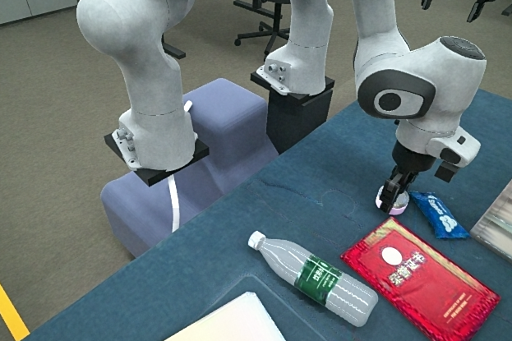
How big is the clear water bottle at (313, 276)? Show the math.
Physical size ≈ 20.7 cm
Edges: (258, 241), (370, 312)
Apparent size = √((370 - 258)² + (312 - 241)²) = 133 px
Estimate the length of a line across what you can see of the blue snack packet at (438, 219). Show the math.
Physical size ≈ 12.7 cm
Edges: (415, 191), (454, 238)
Apparent size = √((454 - 415)² + (238 - 191)²) = 61 px
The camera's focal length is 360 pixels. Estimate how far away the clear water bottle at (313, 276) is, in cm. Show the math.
Depth = focal length × physical size / apparent size = 360 × 20.7 / 133 = 56.0 cm
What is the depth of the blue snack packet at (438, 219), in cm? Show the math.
Depth = focal length × physical size / apparent size = 360 × 12.7 / 61 = 75.0 cm
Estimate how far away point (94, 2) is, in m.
0.527
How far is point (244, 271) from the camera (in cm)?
64.4
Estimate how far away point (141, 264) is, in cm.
65.1
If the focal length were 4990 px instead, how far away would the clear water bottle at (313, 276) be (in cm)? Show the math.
Depth = focal length × physical size / apparent size = 4990 × 20.7 / 133 = 776.6 cm
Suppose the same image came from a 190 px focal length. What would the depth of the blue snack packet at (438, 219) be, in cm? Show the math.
Depth = focal length × physical size / apparent size = 190 × 12.7 / 61 = 39.6 cm
